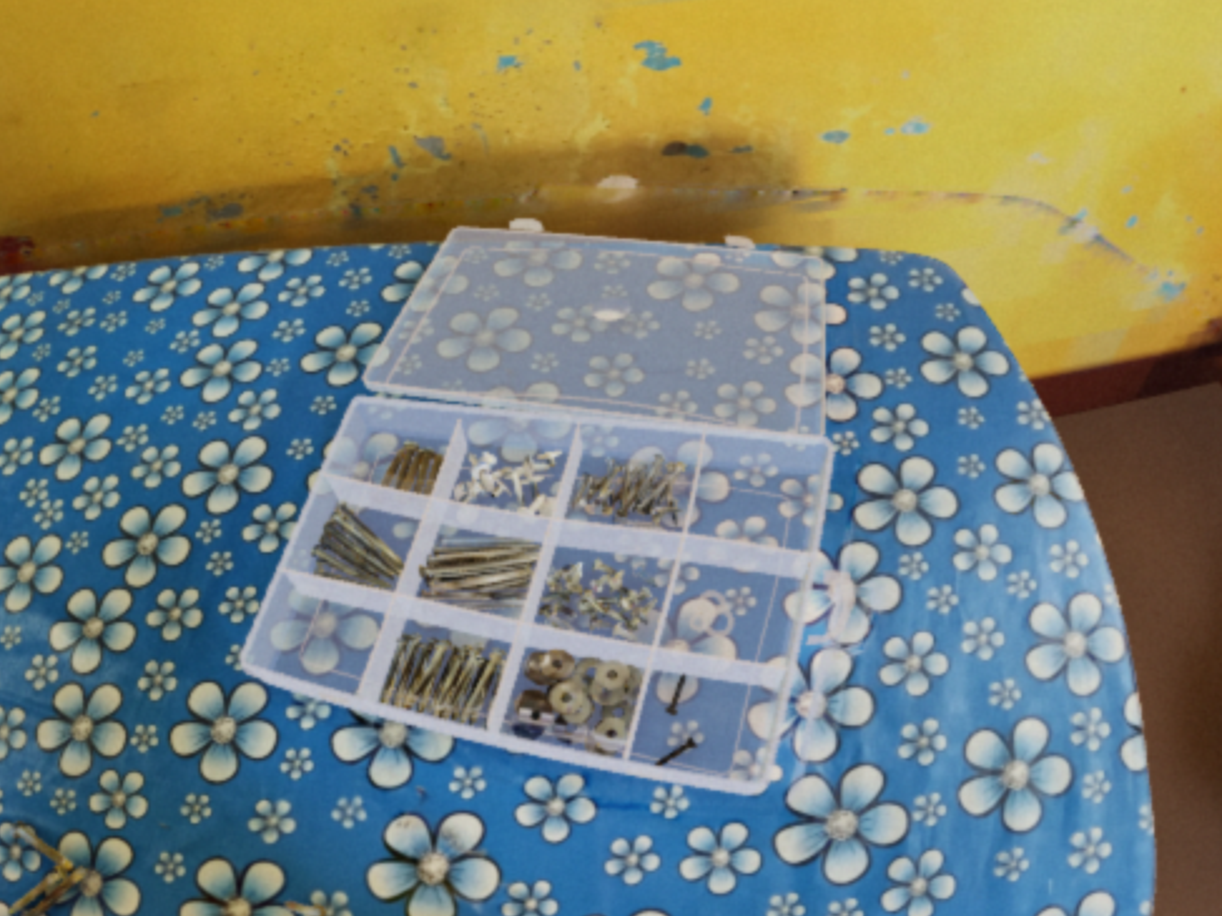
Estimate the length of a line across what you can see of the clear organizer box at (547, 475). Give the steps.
Physical size ≈ 28.7 cm
Edges: (338, 429), (820, 536)
Size in pixels = √((820 − 338)² + (536 − 429)²) = 494 px
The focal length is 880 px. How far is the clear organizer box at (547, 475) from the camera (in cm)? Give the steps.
Depth = focal length × physical size / size in pixels = 880 × 28.7 / 494 = 51.1 cm
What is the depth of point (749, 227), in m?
0.930
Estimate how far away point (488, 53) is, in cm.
75.2
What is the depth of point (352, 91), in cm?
76.9
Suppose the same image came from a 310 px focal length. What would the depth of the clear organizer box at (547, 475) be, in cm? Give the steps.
Depth = focal length × physical size / size in pixels = 310 × 28.7 / 494 = 18.0 cm
